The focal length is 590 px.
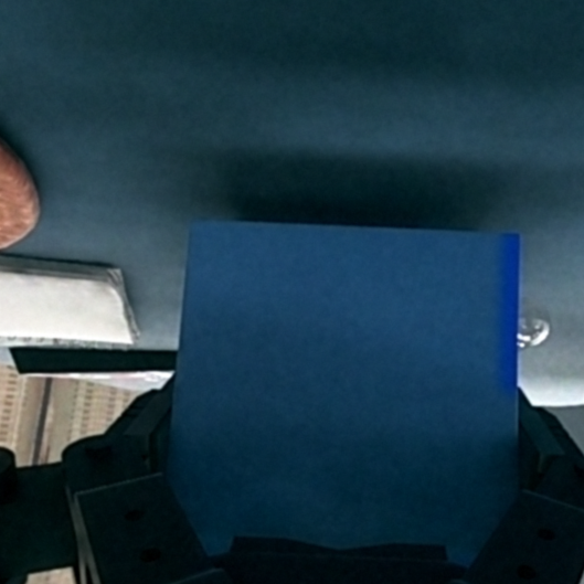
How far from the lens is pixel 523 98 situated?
3.71 inches

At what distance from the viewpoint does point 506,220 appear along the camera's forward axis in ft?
0.48

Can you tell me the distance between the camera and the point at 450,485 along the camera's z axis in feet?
0.38

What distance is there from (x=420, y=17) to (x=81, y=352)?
42.2cm

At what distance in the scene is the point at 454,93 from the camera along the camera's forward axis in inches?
3.73

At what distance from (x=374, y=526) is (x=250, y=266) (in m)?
0.06

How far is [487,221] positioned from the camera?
0.488 feet

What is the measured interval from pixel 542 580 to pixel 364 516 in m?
0.05

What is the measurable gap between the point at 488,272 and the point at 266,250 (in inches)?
1.86

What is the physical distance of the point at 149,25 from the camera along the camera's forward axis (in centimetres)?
8.6

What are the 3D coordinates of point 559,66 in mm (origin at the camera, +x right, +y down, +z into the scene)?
(40, -34, 85)

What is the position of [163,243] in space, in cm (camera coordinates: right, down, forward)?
(-3.8, -1.5, 18.7)

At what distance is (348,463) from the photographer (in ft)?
0.39

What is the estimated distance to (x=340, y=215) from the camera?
153 millimetres

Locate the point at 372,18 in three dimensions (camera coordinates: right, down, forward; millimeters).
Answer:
(11, -37, 80)

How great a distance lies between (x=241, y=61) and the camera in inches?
3.63

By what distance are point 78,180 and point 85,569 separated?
0.290 feet
